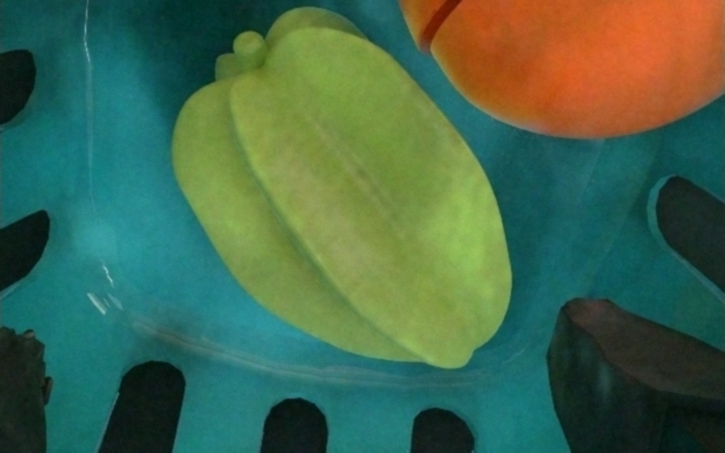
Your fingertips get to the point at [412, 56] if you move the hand 0.017 meters to the right, 0.021 meters up and 0.073 meters forward.
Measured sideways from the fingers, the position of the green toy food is 0.012 meters to the right.
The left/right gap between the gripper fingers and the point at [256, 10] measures 0.013 meters to the left.
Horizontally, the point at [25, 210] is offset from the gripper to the left.
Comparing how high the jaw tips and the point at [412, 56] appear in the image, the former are lower.
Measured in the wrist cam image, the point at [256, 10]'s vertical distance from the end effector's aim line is 0.029 meters up.
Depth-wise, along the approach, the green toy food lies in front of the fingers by 0.039 meters.
